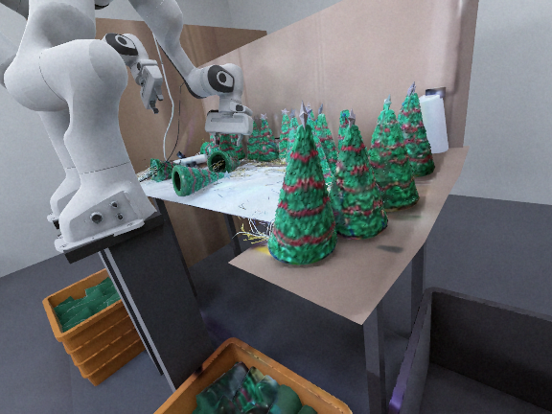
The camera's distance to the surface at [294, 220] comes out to 13.5 in.
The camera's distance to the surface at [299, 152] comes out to 12.4 in.
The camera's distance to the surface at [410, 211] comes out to 18.3 in.
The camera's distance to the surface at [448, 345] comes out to 34.2 in.
